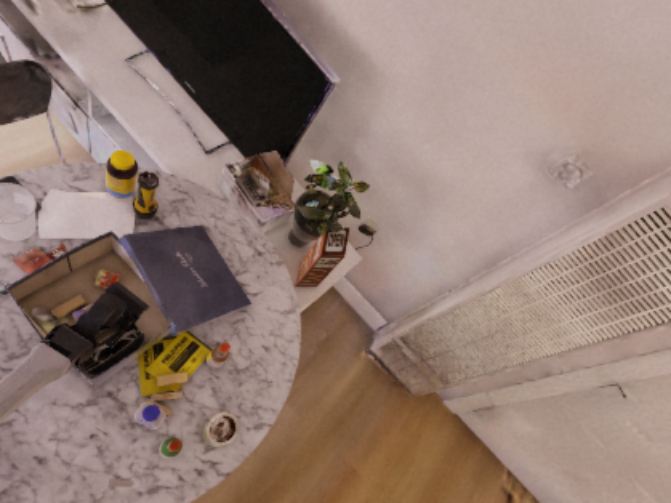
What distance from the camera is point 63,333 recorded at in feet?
3.236

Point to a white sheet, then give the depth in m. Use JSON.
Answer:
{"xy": [72, 220], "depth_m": 1.459}

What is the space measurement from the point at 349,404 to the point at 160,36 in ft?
5.866

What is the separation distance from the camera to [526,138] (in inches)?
52.23

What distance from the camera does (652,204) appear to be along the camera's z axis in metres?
1.034

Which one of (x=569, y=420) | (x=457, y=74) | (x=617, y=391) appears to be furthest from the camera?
(x=569, y=420)

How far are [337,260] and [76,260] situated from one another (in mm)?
741

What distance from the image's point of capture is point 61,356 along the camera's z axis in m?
0.955

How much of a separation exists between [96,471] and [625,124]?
5.316ft

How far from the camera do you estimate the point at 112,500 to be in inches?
48.31

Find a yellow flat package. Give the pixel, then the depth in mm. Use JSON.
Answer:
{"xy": [194, 354], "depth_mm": 1426}

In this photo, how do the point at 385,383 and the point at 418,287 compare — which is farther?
the point at 385,383

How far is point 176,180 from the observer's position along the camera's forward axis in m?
1.635

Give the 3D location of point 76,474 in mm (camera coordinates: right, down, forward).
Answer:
(-622, 550, 1224)

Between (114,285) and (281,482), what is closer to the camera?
(114,285)

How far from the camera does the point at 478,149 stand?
1462 millimetres

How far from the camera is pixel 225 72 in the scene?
1.701 m

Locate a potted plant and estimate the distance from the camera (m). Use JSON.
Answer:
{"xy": [306, 215], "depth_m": 1.578}

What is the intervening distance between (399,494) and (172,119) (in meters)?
1.973

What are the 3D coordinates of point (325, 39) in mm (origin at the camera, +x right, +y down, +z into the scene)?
(-21, -736, 1630)
